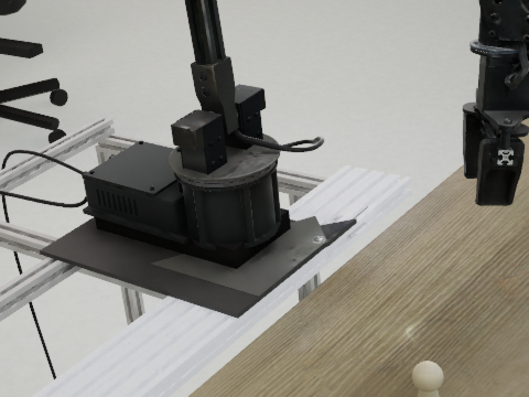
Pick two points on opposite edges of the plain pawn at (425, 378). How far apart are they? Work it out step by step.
Actual span ≈ 2.0 cm
Endpoints: (412, 378), (442, 378)
Apparent span = 442 - 412 = 30 px
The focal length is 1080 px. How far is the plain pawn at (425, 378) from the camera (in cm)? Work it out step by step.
Distance = focal length * actual span / apparent span = 1080 * 2.0 / 30 = 72.0 cm
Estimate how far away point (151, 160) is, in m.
1.074
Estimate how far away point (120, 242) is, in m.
1.058
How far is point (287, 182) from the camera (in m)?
1.200
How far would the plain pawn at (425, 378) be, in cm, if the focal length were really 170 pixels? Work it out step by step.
Distance = focal length * actual span / apparent span = 170 * 2.0 / 30 = 11.3 cm
